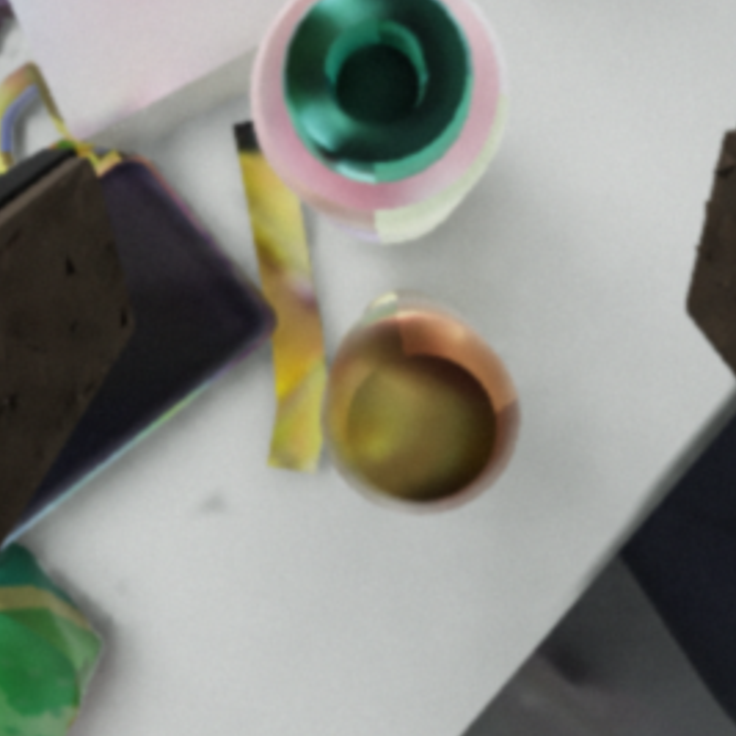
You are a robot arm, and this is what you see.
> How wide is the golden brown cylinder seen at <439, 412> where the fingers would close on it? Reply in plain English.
Something like 4.1 cm.
